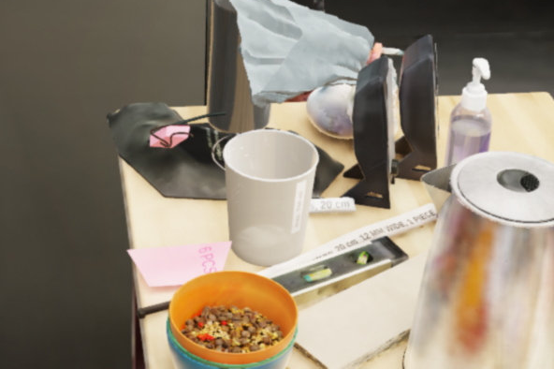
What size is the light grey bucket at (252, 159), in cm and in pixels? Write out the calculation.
Actual span ~ 14.2 cm
Edge pixels: (259, 130), (286, 261)
Apparent span = sqrt((286 - 259)**2 + (261 - 130)**2) = 134 px
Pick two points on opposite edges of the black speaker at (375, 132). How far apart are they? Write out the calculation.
Actual span ~ 17.4 cm
Edge pixels: (365, 205), (387, 58)
Apparent span = sqrt((387 - 365)**2 + (205 - 58)**2) = 149 px
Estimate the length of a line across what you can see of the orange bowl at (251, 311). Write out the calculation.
Actual span ~ 11.9 cm
Edge pixels: (169, 317), (298, 317)
Apparent span = 298 - 169 = 129 px
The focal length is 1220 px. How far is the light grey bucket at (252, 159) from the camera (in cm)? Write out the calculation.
Depth = focal length * actual span / apparent span = 1220 * 14.2 / 134 = 129.3 cm
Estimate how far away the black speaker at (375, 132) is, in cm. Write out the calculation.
Depth = focal length * actual span / apparent span = 1220 * 17.4 / 149 = 142.5 cm
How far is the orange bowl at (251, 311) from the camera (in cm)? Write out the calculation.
Depth = focal length * actual span / apparent span = 1220 * 11.9 / 129 = 112.5 cm
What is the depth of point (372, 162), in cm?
137.3
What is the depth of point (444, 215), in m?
1.071
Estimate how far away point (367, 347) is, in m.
1.177
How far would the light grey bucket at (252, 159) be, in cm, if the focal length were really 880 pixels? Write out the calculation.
Depth = focal length * actual span / apparent span = 880 * 14.2 / 134 = 93.3 cm
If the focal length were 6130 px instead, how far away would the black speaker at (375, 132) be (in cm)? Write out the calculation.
Depth = focal length * actual span / apparent span = 6130 * 17.4 / 149 = 715.9 cm
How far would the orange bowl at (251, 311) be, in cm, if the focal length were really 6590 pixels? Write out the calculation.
Depth = focal length * actual span / apparent span = 6590 * 11.9 / 129 = 607.9 cm
